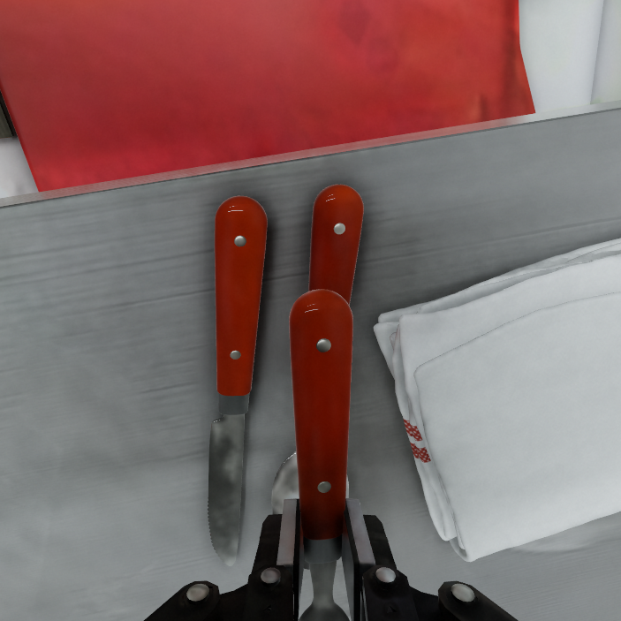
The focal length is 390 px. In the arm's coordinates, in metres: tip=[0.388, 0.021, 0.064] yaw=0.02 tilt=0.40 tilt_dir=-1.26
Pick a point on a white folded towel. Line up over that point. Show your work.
White folded towel: at (517, 458)
Going straight down, the gripper lands at: (303, 422)
Gap right in the picture ≈ 0.098 m
Gap up in the picture ≈ -0.006 m
Picture right, in the arm's axes = (cos(yaw), sin(yaw)) = (cos(0.02), sin(0.02)) = (1.000, 0.020)
Picture up, in the arm's axes = (-sin(yaw), cos(yaw)) = (-0.020, 1.000)
Move = gap right * picture right + gap up * picture up = 0.098 * (1.000, 0.020) + (-0.006) * (-0.020, 1.000) = (0.098, -0.004) m
New position = tip + move = (0.388, 0.021) + (0.098, -0.004) = (0.486, 0.017) m
Distance to move = sqrt(0.098^2 + (-0.004)^2) = 0.098 m
Lined up before moving (within 0.02 m)? 0.098 >= 0.02, so no
